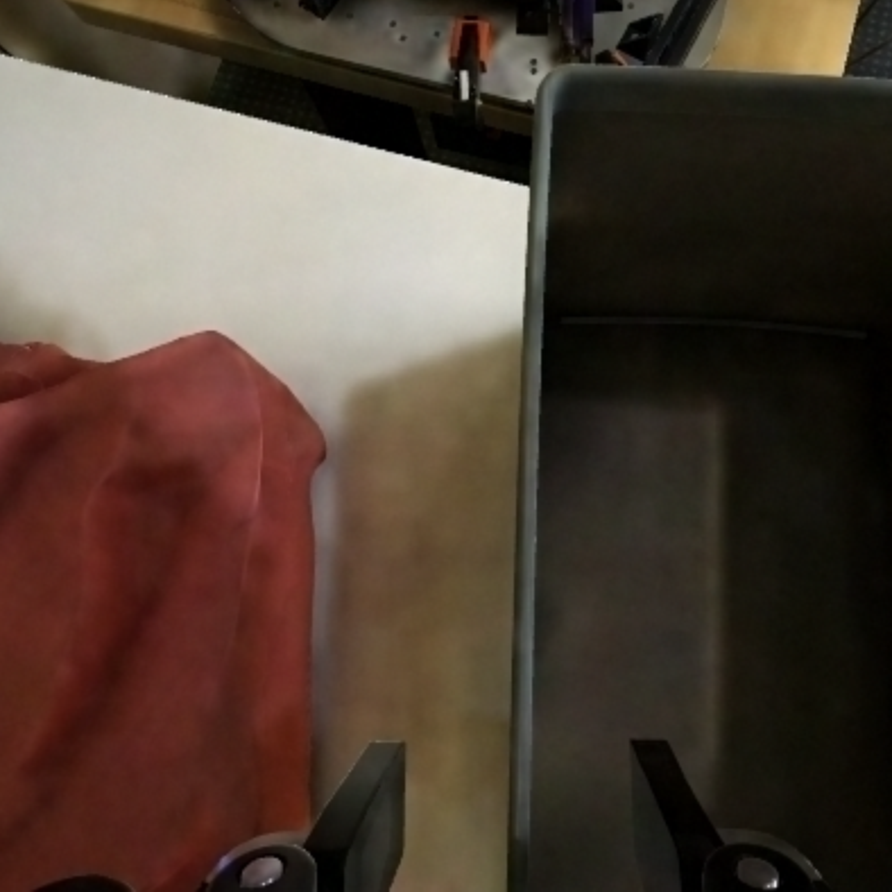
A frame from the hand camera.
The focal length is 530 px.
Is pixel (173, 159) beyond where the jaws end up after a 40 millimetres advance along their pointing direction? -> Yes.
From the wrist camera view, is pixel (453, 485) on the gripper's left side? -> Yes.
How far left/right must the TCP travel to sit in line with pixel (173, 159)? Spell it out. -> Left one hundred fifty-eight millimetres.
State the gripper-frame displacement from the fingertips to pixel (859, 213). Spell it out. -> Right eighty-six millimetres, up one hundred thirty millimetres, forward twelve millimetres.
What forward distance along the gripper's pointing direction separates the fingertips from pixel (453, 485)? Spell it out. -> One hundred five millimetres.
